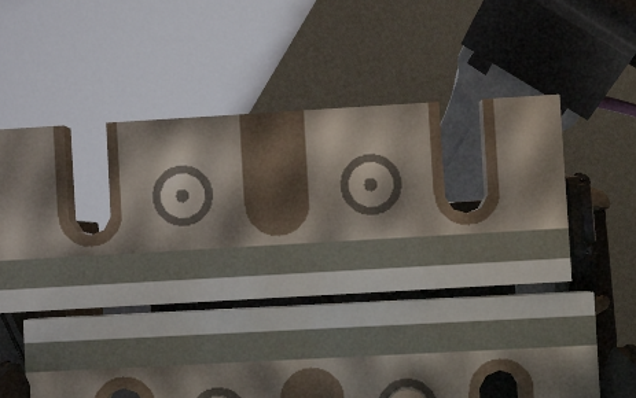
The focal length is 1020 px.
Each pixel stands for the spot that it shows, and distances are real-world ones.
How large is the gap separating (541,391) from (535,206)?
2.7 cm

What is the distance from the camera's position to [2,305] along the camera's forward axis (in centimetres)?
15.2

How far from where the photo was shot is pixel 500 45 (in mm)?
452

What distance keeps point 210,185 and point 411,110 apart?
0.104ft

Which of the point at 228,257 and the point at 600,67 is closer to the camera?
the point at 228,257

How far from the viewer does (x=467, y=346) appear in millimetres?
151

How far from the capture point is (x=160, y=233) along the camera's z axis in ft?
0.50

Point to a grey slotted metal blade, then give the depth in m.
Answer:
[427, 368], 0.151 m

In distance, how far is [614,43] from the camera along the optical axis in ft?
1.39

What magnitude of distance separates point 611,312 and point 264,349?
10.2 cm

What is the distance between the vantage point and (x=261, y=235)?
15.1cm

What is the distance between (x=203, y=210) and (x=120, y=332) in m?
0.02

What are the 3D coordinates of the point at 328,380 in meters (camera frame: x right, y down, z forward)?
(0.002, 0.027, 0.151)

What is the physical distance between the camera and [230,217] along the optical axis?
5.96 inches

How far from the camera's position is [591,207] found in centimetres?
15.0

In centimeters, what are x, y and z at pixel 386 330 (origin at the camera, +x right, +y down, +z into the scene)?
(1.0, 1.9, 15.2)

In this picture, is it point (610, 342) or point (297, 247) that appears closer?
point (297, 247)

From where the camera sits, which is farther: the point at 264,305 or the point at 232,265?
the point at 264,305
